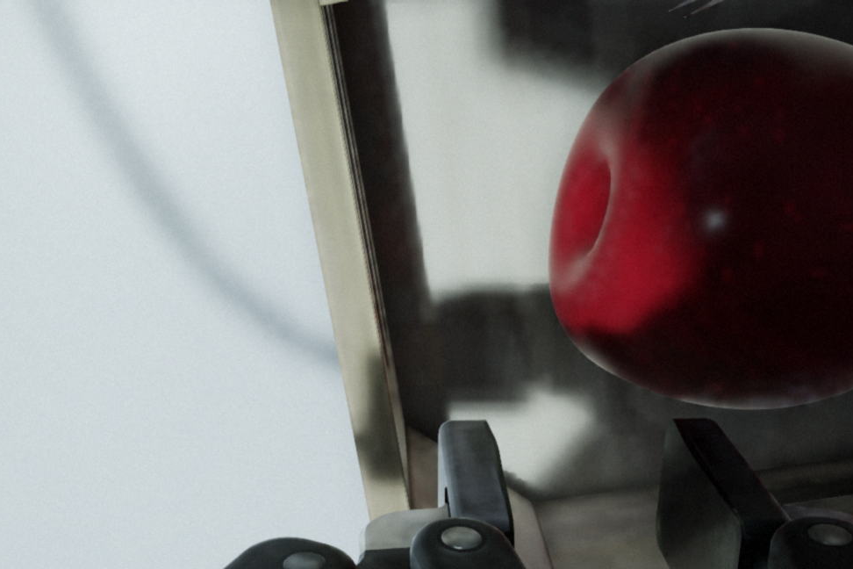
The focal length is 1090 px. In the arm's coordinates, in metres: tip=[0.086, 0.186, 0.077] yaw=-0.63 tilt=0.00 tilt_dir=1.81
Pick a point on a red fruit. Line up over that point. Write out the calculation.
Red fruit: at (778, 208)
Spot straight below the gripper: (505, 307)
Offset right in the image ≈ 0.034 m
Offset up in the image ≈ 0.038 m
Image right, in the arm's axes = (cos(yaw), sin(yaw)) = (cos(-0.63), sin(-0.63)) = (0.808, -0.589)
Image up, in the arm's axes = (-sin(yaw), cos(yaw)) = (0.589, 0.808)
Move = offset right · image right + offset up · image up = 0.034 · (0.808, -0.589) + 0.038 · (0.589, 0.808) = (0.050, 0.011) m
Target = tip + move = (0.086, 0.186) + (0.050, 0.011) = (0.136, 0.197) m
Distance to move = √(0.050² + 0.011²) = 0.051 m
Lined up before moving (within 0.02 m)? 0.051 ≥ 0.02, so no
